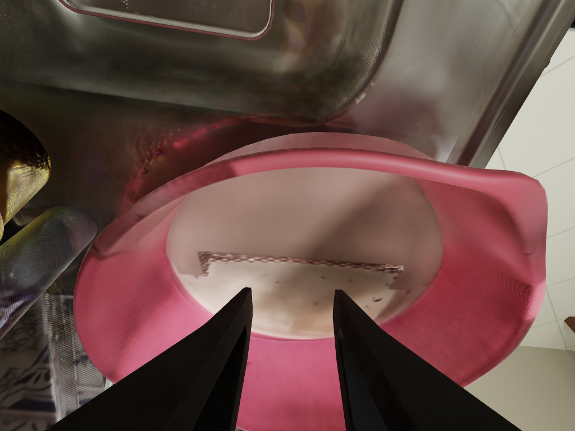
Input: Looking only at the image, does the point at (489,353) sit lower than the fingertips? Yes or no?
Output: Yes.
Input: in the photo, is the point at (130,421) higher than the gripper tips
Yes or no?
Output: No.
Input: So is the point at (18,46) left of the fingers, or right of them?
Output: Easy: left.
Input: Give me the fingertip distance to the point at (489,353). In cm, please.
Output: I'd put it at 21.6 centimetres.
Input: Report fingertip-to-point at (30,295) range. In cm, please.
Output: That's about 26.1 centimetres.
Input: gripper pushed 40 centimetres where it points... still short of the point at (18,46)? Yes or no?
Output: no
